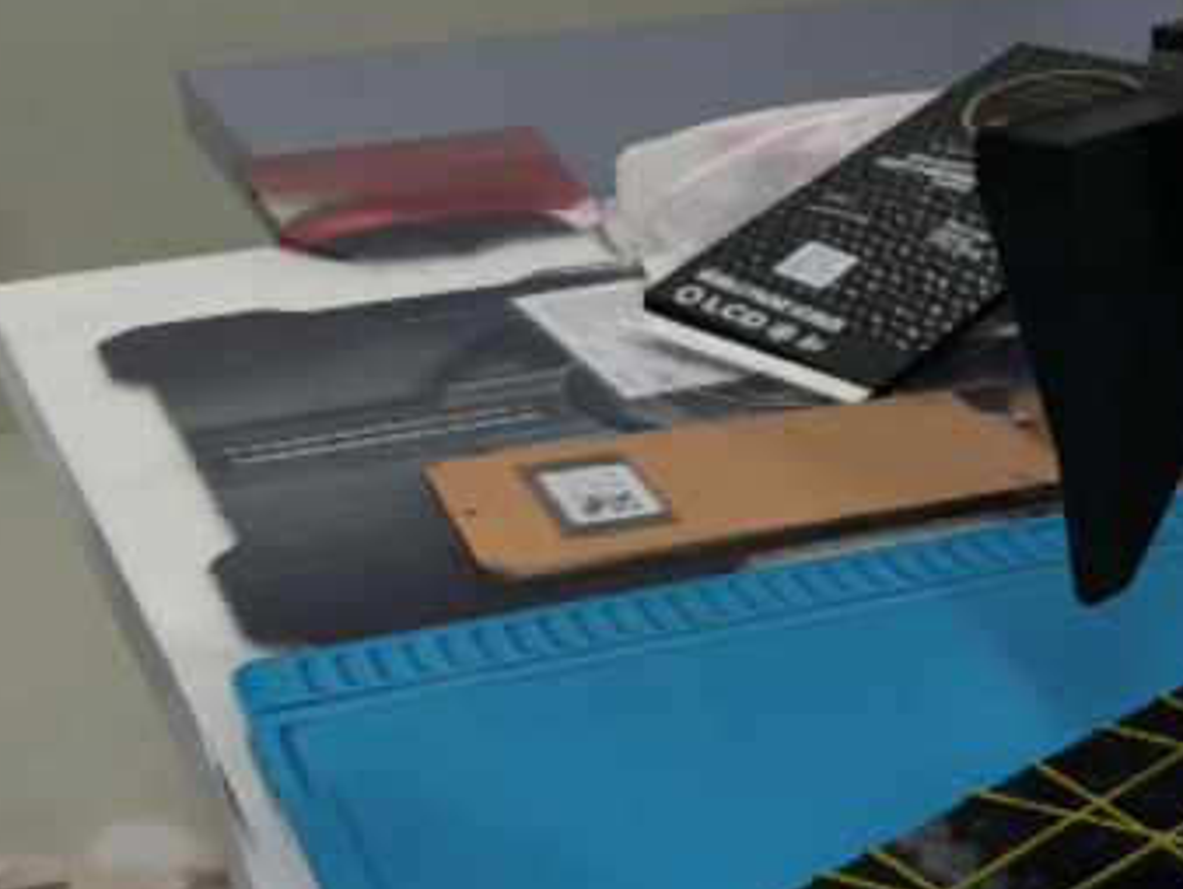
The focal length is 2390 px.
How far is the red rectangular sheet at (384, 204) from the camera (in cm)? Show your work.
True size ~ 11.0 cm
Opposite edges: (270, 218), (580, 182)
Size in the image = sqrt((580 - 270)**2 + (218 - 182)**2) = 312 px
Depth = focal length * true size / size in the image = 2390 * 11.0 / 312 = 84.3 cm
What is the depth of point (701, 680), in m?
0.467
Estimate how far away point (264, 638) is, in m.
0.493
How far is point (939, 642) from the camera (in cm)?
48.0
